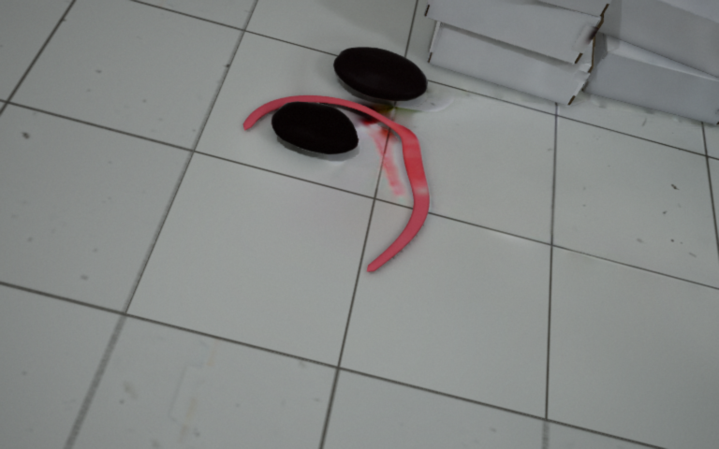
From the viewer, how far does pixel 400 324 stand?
107.2cm

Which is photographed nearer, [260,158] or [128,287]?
[128,287]

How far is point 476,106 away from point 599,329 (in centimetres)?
47.4

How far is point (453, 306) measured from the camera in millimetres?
1106

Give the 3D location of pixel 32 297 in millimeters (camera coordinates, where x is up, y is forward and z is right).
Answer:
(-101, 989, -448)

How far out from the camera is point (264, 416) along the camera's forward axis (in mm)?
958

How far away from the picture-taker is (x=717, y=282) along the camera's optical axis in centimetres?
122.9

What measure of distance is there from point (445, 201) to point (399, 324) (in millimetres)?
251

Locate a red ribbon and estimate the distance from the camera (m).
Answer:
[418, 219], 1.173 m

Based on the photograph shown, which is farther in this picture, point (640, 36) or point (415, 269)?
point (640, 36)

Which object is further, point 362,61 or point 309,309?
point 362,61

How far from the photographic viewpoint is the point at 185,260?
1064 mm

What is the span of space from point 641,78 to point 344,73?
0.575 m

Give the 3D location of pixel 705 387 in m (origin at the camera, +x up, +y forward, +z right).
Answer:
(-0.251, 1.108, 0.531)

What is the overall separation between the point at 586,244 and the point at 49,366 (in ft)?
2.788

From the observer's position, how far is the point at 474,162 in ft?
4.190

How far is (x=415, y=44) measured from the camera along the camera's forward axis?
4.661 ft

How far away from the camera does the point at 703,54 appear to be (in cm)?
134.1
